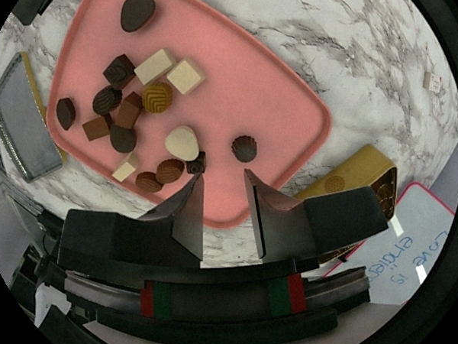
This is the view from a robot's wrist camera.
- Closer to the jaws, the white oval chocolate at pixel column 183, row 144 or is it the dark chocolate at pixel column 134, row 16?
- The white oval chocolate.
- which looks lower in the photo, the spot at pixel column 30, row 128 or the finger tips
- The finger tips.
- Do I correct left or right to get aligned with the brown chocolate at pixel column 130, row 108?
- Left.
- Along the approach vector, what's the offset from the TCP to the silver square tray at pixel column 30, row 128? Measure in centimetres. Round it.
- About 7 centimetres.
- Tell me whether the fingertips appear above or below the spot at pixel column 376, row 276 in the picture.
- Above.
